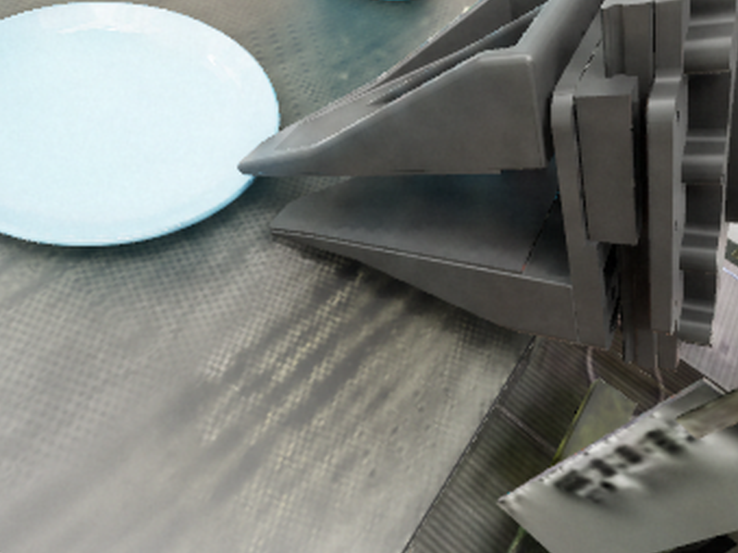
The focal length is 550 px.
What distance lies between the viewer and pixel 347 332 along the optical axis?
0.144m

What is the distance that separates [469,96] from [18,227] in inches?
4.22

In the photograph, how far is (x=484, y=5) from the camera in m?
0.131

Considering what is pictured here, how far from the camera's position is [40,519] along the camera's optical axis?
0.108 metres

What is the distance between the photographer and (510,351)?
0.153 m

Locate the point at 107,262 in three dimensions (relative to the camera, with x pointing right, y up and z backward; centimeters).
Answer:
(-6.7, 0.4, -13.8)

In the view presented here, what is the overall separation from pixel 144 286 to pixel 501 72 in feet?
0.326

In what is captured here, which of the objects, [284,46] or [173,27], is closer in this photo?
[173,27]

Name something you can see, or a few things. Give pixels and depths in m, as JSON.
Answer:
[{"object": "blue plate", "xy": [94, 142], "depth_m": 0.152}]

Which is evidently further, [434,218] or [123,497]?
[434,218]

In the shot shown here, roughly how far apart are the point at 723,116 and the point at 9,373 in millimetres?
146

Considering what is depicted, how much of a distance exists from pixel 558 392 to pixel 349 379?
0.969m

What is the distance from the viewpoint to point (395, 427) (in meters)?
0.134

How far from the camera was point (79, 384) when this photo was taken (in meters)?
0.122

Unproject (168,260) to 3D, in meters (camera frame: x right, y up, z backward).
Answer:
(-0.053, 0.004, -0.142)

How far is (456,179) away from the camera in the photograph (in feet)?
0.470

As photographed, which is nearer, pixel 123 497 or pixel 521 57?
pixel 521 57

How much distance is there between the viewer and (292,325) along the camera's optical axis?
14.1cm
